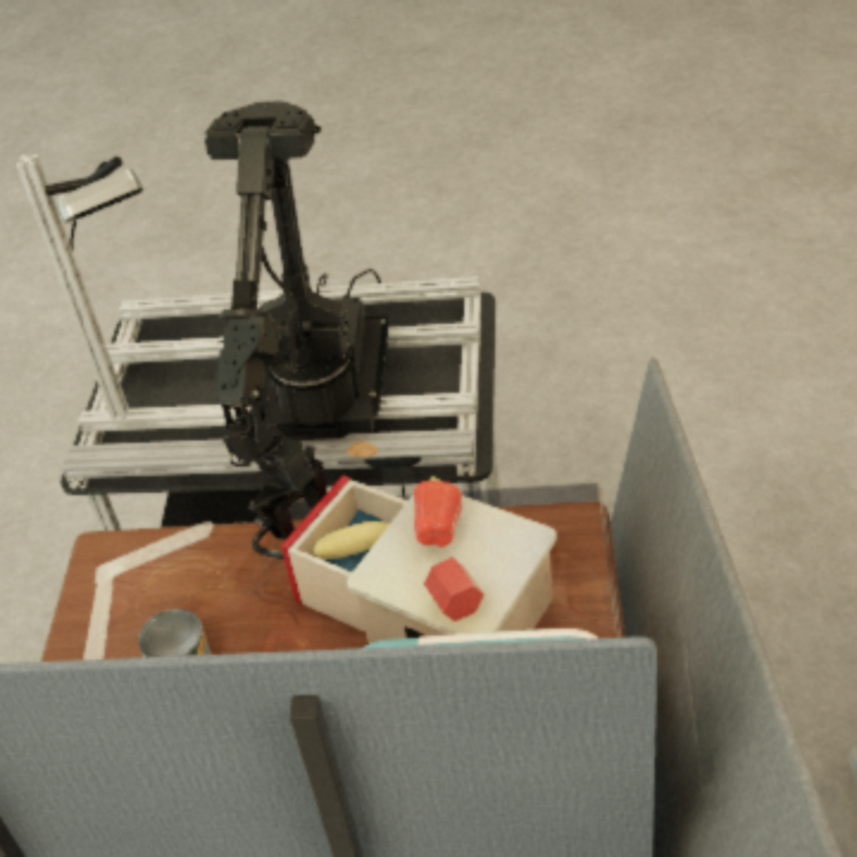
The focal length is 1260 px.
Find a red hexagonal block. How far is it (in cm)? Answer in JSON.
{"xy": [448, 584], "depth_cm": 112.4}
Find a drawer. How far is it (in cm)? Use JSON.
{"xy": [327, 593], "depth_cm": 127.5}
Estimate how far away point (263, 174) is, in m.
1.24
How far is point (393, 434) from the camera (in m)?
1.47
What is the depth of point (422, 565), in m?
1.20
